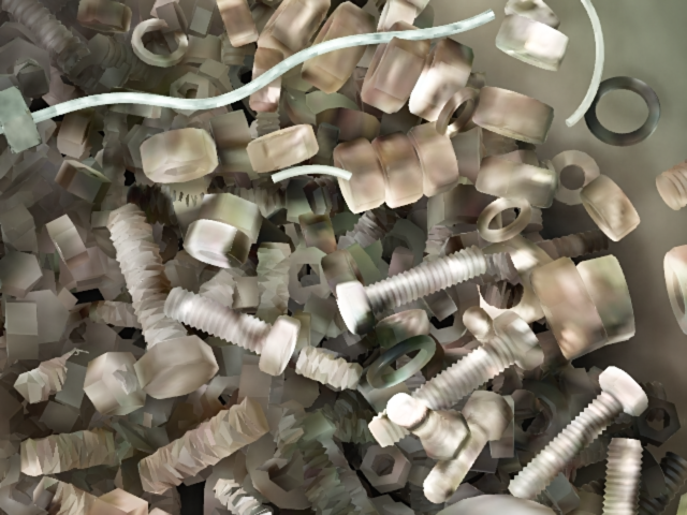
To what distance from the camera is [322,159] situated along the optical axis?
37.4 centimetres

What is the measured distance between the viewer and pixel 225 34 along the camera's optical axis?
393 mm

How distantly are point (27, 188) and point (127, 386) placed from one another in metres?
0.050

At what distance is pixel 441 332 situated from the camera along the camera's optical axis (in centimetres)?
37.1

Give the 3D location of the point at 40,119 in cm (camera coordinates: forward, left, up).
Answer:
(34.5, 6.6, 3.0)

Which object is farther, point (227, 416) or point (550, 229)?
point (550, 229)

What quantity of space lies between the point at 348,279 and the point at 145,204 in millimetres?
59

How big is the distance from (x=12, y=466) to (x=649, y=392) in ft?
0.493

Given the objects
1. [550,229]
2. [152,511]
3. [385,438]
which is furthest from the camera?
[550,229]

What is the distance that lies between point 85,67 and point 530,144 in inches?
4.38

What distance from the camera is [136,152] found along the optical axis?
37.9cm

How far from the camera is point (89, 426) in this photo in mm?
368

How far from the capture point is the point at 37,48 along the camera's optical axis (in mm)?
375

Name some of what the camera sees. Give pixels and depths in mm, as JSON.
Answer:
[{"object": "thin bright bolt", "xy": [629, 393], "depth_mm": 355}, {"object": "chunky beige hardware", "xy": [578, 325], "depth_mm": 357}]

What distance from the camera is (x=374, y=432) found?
0.343m

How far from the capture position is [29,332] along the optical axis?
1.142 feet

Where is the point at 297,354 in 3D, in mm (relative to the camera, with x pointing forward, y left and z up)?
(360, 10, -22)

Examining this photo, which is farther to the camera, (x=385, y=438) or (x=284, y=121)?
(x=284, y=121)
